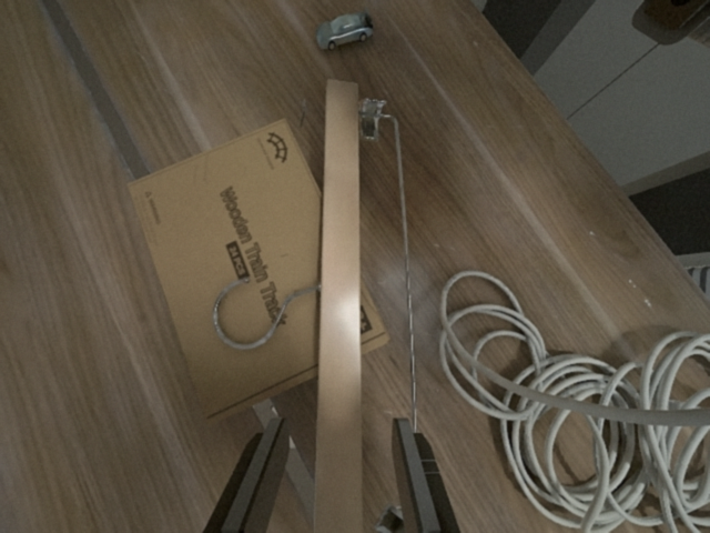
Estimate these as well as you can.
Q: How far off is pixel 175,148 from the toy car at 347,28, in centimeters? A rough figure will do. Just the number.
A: 25
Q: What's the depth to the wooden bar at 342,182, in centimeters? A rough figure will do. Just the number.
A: 16
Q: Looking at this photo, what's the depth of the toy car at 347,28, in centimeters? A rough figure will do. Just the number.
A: 25
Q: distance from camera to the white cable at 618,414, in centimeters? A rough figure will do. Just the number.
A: 8
